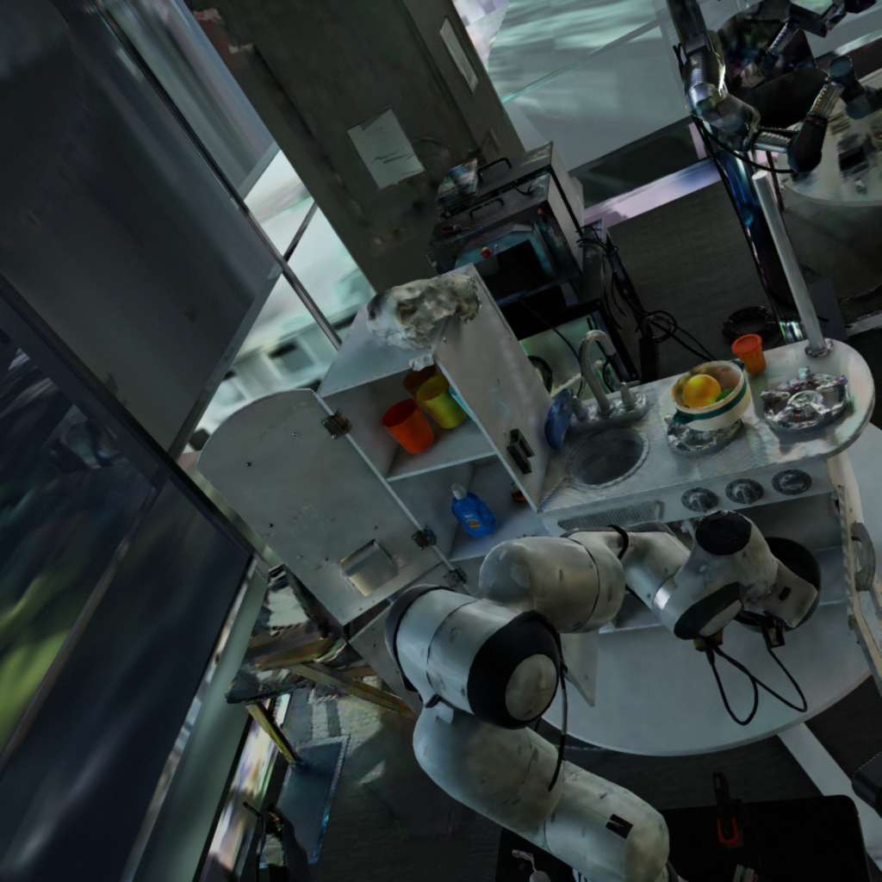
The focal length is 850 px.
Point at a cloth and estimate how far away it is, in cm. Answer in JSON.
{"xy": [419, 304], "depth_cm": 144.2}
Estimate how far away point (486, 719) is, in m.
0.838
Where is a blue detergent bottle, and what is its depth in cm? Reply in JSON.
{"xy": [465, 507], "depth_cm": 167.8}
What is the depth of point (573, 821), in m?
1.013
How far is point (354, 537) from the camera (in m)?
1.657
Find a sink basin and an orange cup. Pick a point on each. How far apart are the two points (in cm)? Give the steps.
Sink basin: at (621, 448), depth ≈ 162.7 cm
Orange cup: at (412, 418), depth ≈ 155.8 cm
Gap across the image ≈ 40.2 cm
Depth gap = 162.7 - 155.8 = 6.9 cm
Total distance = sqrt(gap across the image^2 + depth gap^2) = sqrt(40.2^2 + 6.9^2) = 40.8 cm
